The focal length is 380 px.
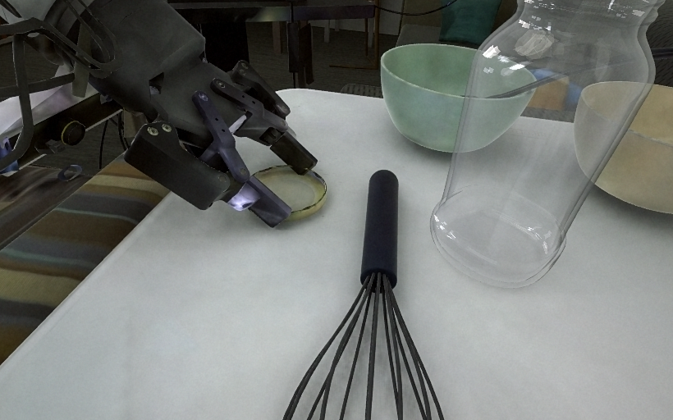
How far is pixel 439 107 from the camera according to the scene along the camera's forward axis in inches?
12.30

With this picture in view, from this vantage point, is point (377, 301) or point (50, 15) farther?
point (50, 15)

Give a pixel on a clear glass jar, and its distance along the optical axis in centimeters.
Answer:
(545, 139), 17.2 centimeters

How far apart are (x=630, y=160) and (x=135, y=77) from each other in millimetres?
349

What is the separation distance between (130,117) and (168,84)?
0.43 meters

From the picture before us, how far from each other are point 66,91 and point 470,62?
38.0cm

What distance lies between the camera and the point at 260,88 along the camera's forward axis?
31.5cm

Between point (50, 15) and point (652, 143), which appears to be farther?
point (652, 143)

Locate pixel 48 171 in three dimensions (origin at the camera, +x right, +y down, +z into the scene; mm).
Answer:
(-553, -74, 735)

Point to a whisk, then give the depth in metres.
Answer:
(386, 239), 0.231 metres

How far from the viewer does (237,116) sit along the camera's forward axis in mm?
279

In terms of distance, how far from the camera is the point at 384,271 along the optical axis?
0.21 m

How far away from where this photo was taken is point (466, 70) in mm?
419

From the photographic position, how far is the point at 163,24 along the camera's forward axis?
233mm

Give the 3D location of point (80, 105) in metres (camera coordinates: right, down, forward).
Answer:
(-0.192, -0.079, 0.286)

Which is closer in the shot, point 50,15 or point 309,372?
point 309,372

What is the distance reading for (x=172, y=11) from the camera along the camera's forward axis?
0.803 feet

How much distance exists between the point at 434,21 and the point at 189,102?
186.8 cm

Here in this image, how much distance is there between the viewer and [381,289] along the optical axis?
0.22m
